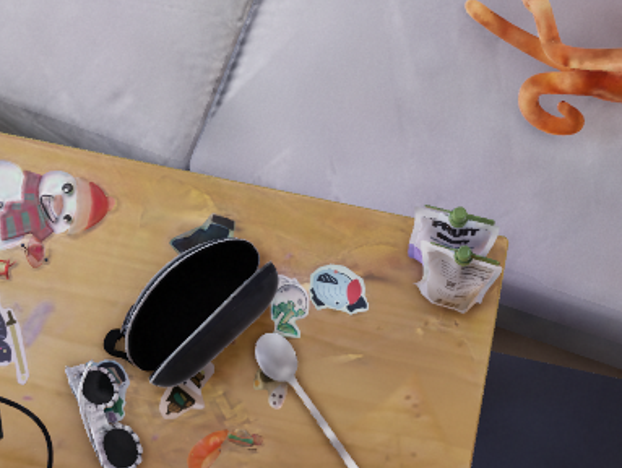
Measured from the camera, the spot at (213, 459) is four feet away.
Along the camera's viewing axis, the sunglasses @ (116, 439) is four feet out.
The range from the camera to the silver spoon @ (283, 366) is four feet.
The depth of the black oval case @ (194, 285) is five feet.
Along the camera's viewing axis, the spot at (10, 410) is four feet out.
